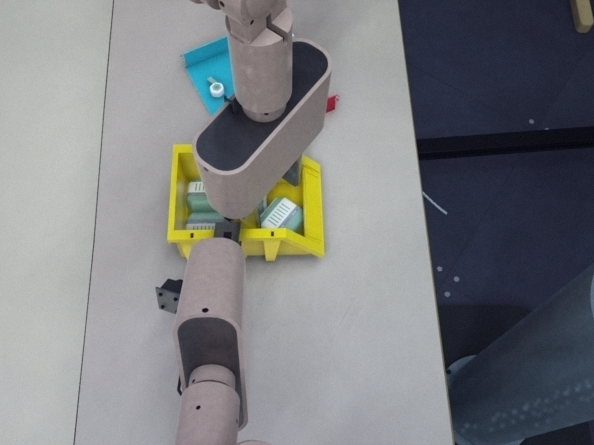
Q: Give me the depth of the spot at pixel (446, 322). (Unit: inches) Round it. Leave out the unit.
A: 60
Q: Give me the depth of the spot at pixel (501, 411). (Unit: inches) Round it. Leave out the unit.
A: 44
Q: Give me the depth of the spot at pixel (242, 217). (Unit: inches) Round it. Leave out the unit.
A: 24
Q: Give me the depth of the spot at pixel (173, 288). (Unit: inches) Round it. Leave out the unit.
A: 24
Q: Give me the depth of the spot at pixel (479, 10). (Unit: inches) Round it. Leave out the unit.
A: 75
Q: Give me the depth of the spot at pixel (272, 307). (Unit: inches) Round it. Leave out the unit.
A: 29
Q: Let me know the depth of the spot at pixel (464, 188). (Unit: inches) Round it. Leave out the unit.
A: 67
